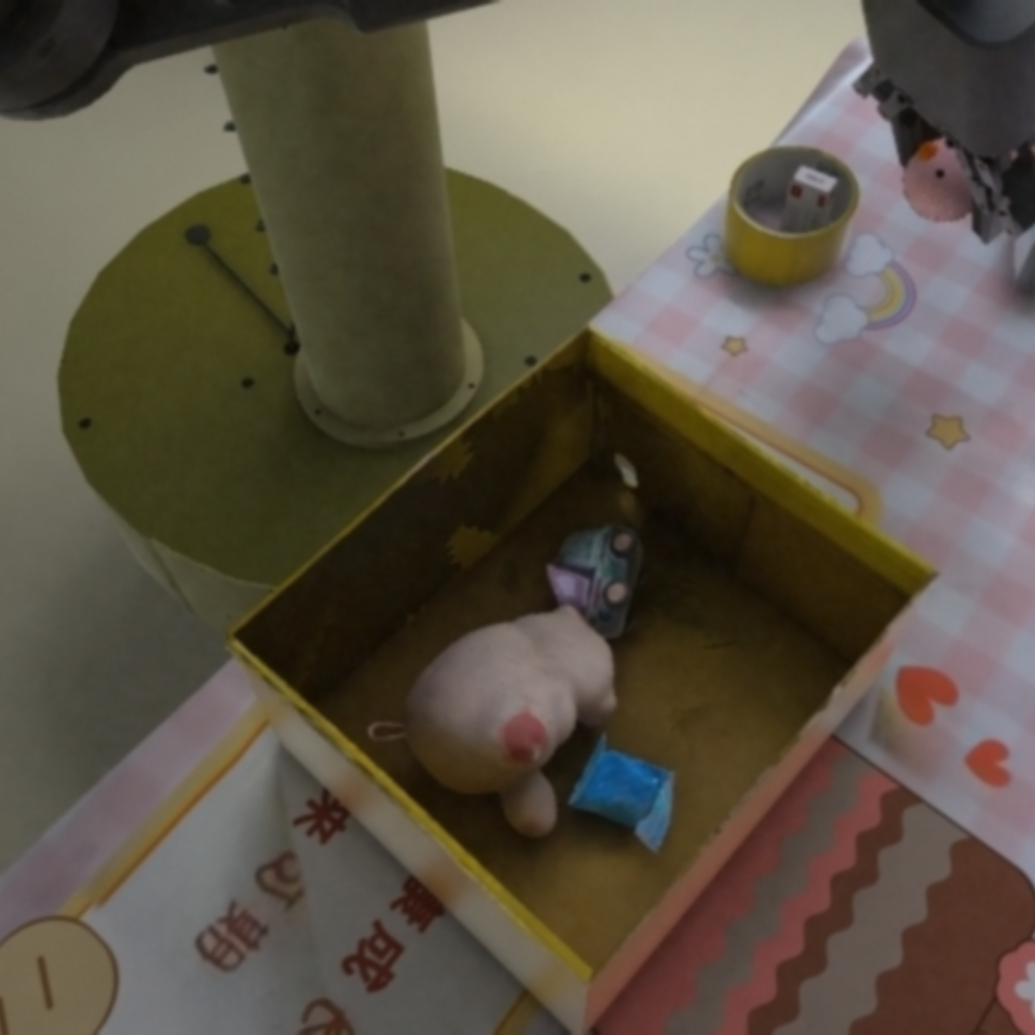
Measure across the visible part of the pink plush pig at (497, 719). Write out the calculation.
Real size: about 10.5 cm
Edges: (454, 788), (570, 606)
Apparent size = sqrt((570 - 454)^2 + (788 - 606)^2) = 216 px
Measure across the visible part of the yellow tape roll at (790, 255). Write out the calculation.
Real size: about 9.6 cm
Edges: (778, 284), (801, 146)
Apparent size = sqrt((801 - 778)^2 + (284 - 146)^2) = 140 px
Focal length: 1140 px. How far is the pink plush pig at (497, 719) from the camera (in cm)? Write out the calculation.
Distance from the camera = focal length * real size / apparent size = 1140 * 10.5 / 216 = 55.4 cm
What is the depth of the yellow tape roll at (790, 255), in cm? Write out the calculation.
Distance from the camera = focal length * real size / apparent size = 1140 * 9.6 / 140 = 78.2 cm
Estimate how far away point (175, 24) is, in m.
0.30
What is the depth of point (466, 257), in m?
1.26
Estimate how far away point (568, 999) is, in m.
0.47
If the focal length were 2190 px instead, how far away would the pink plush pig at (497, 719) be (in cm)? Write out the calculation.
Distance from the camera = focal length * real size / apparent size = 2190 * 10.5 / 216 = 106.5 cm
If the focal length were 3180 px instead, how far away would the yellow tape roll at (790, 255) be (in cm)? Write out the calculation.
Distance from the camera = focal length * real size / apparent size = 3180 * 9.6 / 140 = 218.1 cm
